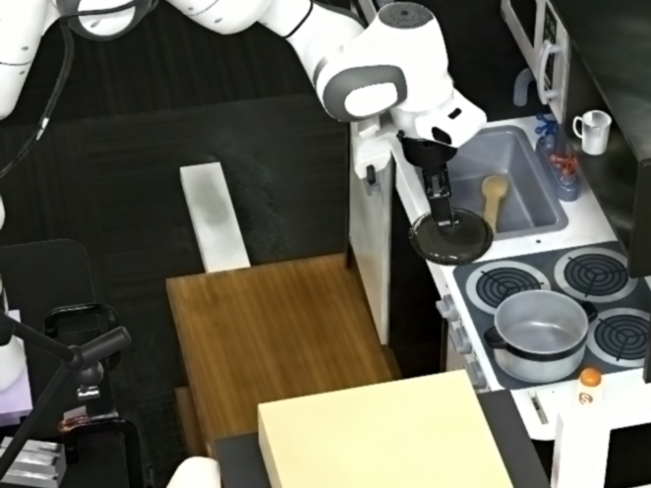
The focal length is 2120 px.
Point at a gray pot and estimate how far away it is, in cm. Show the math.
Pixel: (535, 325)
Edge pixels: (494, 318), (584, 350)
Size in the image = sqrt((584 - 494)^2 + (350 - 318)^2) = 96 px
Actual size: about 12.5 cm
Distance = focal length * actual size / size in the image = 2120 * 12.5 / 96 = 276.0 cm
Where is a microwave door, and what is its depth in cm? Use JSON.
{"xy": [550, 45], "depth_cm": 282.5}
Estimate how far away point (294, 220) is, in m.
4.37
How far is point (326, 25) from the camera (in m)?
2.81
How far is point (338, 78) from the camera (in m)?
2.74
